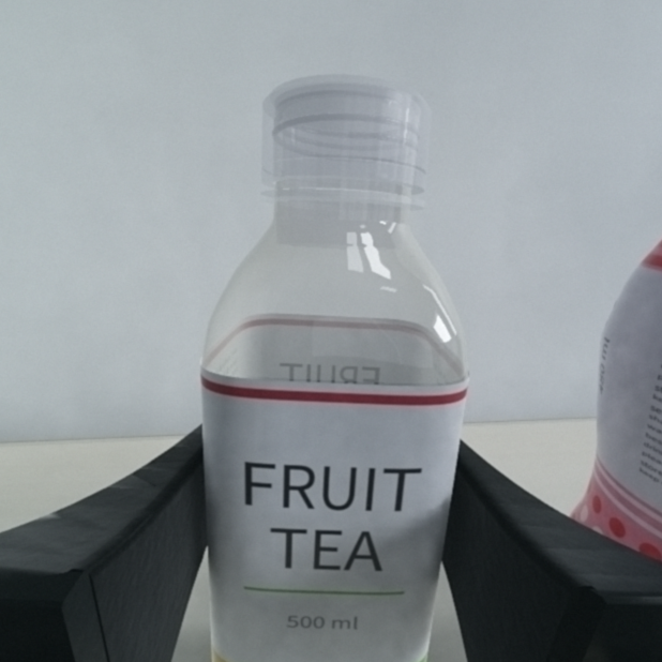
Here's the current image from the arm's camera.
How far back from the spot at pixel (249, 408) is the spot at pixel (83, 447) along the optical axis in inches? 8.1 in
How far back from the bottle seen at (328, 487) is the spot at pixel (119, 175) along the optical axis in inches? 6.3 in
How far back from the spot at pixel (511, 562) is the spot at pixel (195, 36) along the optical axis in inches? 6.1 in
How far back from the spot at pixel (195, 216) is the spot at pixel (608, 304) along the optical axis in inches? 2.1 in
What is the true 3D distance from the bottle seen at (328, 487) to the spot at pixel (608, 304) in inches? 13.0 in
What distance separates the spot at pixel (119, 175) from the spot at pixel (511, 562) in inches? 10.9 in
